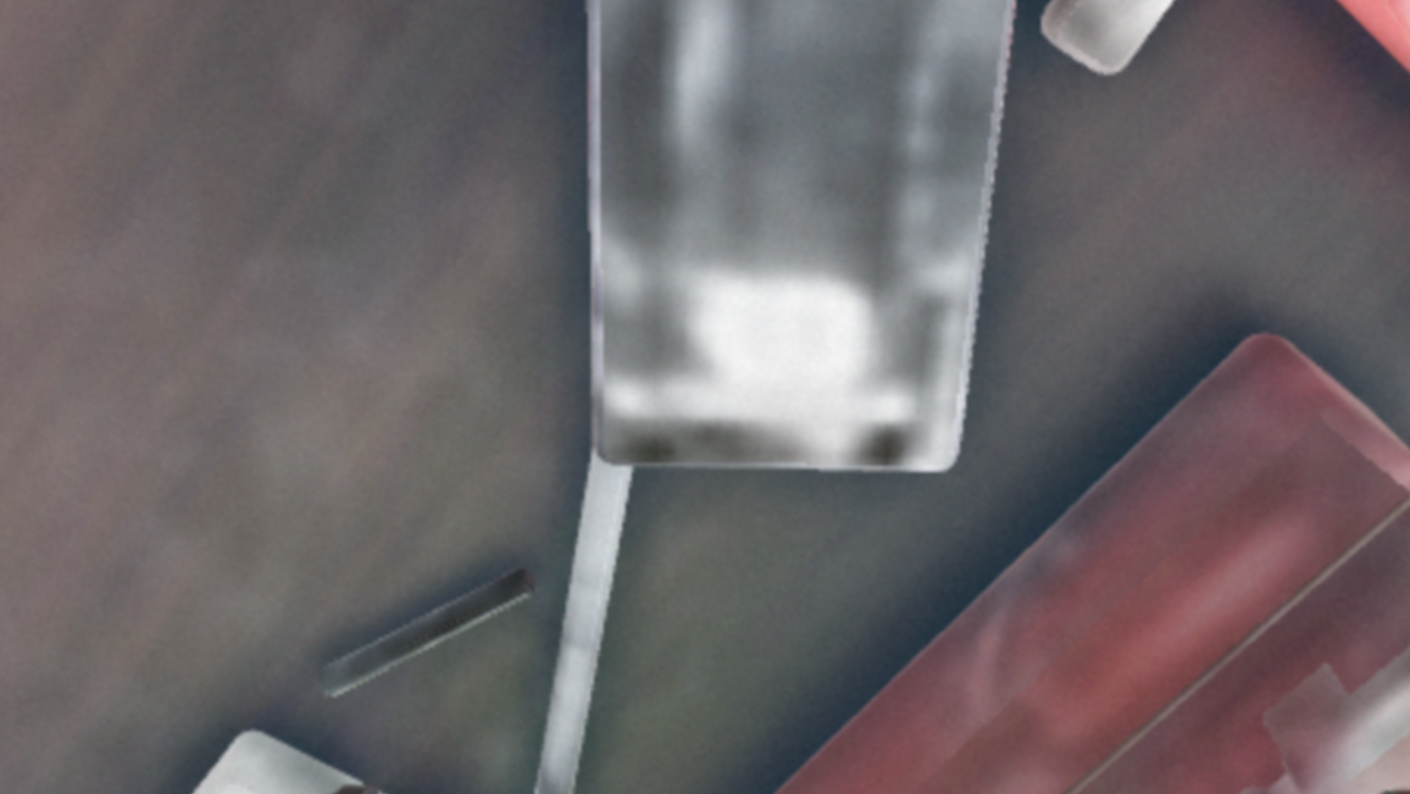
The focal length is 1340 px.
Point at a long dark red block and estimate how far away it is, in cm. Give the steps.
Position in the image: (1070, 608)
Edge pixels: (957, 615), (1104, 768)
Apparent span = √((1104 − 957)² + (768 − 615)²) = 212 px
Physical span ≈ 3.3 cm
Depth = focal length × physical span / apparent span = 1340 × 3.3 / 212 = 20.9 cm
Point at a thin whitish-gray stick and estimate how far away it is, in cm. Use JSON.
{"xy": [595, 586], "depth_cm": 21.8}
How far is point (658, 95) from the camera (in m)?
0.170
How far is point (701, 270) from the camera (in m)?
0.181
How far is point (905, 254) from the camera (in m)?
0.180
